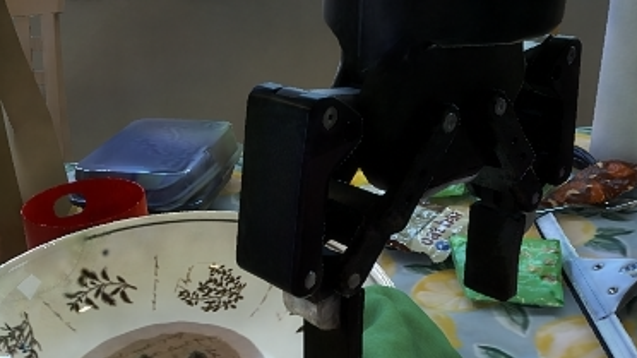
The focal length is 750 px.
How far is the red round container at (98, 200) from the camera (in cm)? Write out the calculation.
True span ≈ 12.0 cm
Edge pixels: (24, 223), (142, 188)
Span in pixels = √((142 − 24)² + (223 − 188)²) = 123 px
Depth = focal length × true span ÷ span in pixels = 750 × 12.0 ÷ 123 = 73.2 cm
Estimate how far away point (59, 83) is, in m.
1.490
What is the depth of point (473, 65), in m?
0.245
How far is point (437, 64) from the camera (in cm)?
23.3
